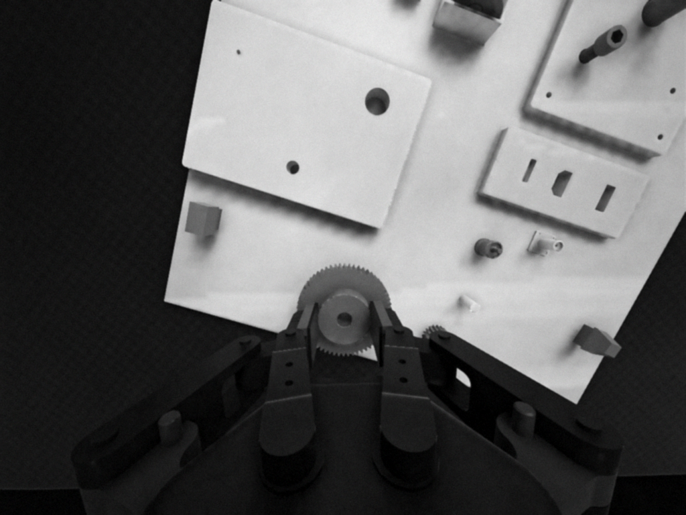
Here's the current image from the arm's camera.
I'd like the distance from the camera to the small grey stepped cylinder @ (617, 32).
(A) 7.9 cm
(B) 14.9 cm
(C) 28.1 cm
B
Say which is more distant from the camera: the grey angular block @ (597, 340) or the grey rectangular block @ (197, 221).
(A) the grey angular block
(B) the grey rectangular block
A
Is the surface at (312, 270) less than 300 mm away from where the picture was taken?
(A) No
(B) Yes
B
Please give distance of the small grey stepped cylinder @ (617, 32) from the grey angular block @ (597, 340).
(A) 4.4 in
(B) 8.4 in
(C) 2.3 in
B
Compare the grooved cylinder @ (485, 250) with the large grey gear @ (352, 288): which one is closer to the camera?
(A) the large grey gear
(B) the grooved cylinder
A
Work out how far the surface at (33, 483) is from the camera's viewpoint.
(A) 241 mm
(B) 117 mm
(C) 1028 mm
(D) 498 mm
A
